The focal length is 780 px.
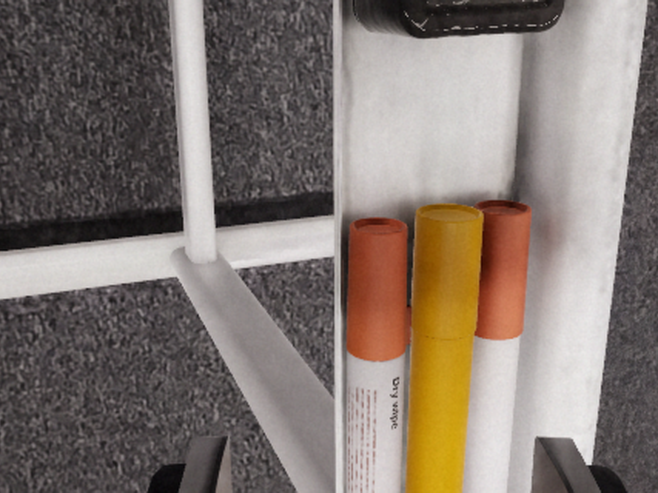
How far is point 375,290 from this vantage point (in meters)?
0.230

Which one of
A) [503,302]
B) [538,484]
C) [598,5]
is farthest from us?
[503,302]

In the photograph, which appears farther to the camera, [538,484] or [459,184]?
[459,184]

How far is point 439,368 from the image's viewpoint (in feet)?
0.801

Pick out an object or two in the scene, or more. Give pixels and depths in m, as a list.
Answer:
- white marker (381, 436): 0.246 m
- yellow-orange marker (439, 438): 0.252 m

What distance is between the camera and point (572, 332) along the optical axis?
0.839 feet

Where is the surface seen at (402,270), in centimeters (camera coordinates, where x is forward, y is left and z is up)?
(23.2, -2.2, -0.7)

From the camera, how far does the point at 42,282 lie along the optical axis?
2.883ft

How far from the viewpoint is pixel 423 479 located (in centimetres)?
25.9

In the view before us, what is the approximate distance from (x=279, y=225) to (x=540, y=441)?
0.825m

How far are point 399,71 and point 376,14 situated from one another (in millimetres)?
28

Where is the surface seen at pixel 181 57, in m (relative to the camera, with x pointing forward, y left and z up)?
(0.801, 0.151, 0.193)

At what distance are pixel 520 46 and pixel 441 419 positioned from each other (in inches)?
4.73

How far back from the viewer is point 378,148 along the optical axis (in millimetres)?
235

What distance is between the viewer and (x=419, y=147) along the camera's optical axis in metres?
0.240

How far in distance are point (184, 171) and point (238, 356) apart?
0.889 feet

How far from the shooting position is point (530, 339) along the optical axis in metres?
0.269

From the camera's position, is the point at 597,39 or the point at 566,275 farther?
the point at 566,275
